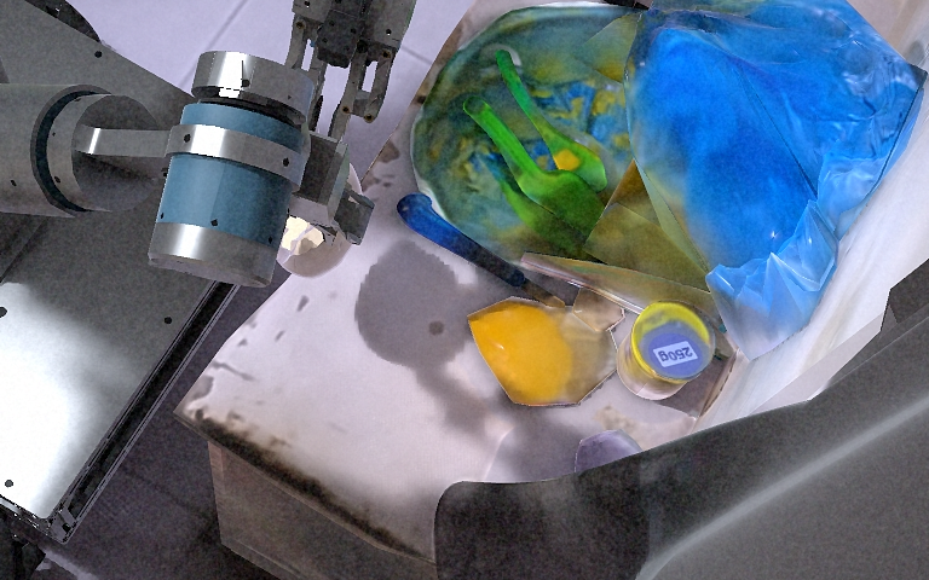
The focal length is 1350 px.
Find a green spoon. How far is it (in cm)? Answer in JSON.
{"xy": [593, 168], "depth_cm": 134.7}
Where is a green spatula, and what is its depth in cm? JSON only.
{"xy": [549, 185], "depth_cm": 131.6}
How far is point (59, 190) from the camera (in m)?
0.702
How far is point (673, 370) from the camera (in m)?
1.213
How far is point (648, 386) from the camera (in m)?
1.251
